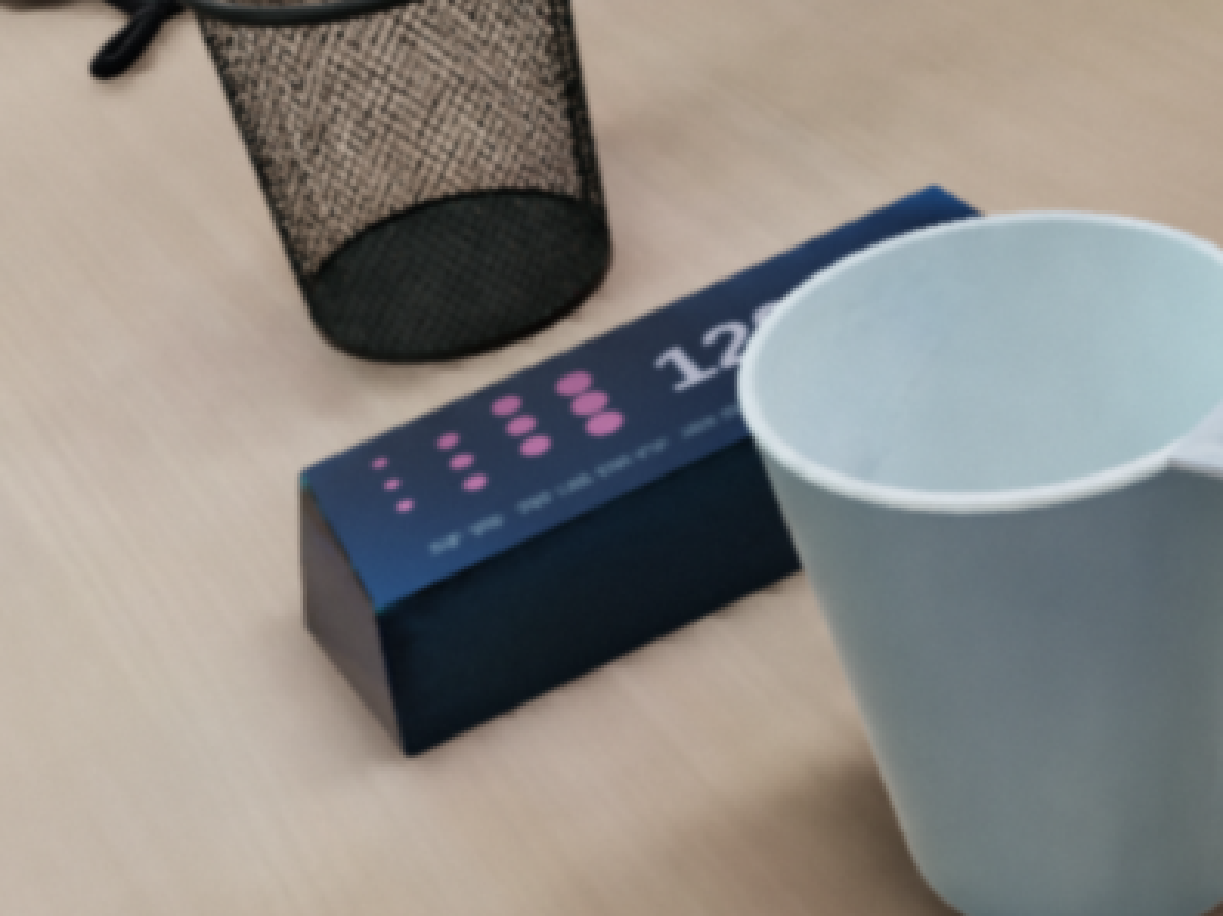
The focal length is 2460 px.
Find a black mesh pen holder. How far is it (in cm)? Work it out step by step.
Pixel: (450, 307)
Edges: (254, 171), (588, 113)
Size in the image = sqrt((588 - 254)^2 + (171 - 113)^2) = 339 px
Actual size ≈ 8.7 cm
Distance from the camera = focal length * actual size / size in the image = 2460 * 8.7 / 339 = 63.1 cm
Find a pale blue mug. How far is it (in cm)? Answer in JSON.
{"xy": [1032, 685], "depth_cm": 36.8}
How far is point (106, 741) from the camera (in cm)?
51.8
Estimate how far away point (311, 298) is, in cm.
61.4
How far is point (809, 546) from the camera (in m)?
0.377
